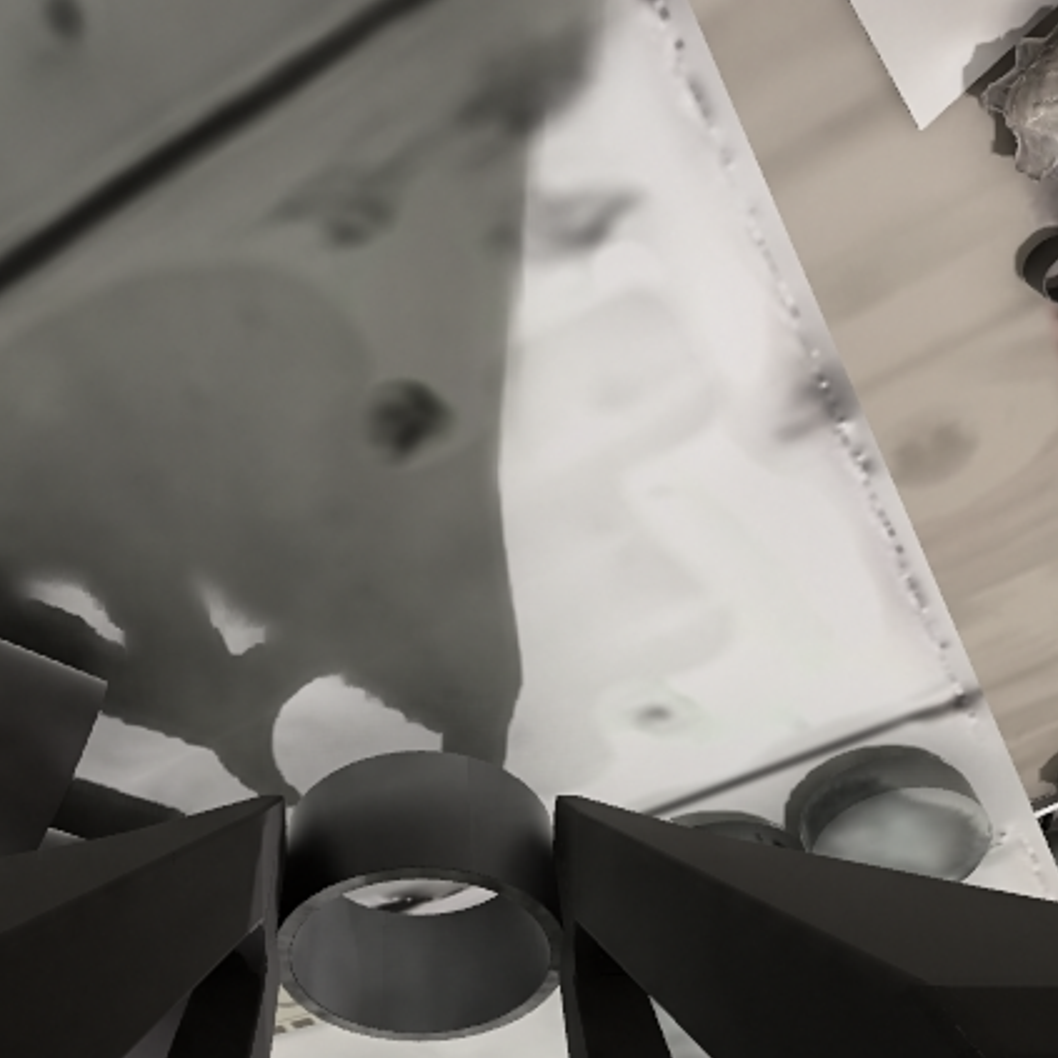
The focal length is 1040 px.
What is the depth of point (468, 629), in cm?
11.3
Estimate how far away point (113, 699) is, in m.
0.119
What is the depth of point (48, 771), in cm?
9.8
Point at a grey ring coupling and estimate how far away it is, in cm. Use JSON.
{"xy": [428, 996], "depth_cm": 11.3}
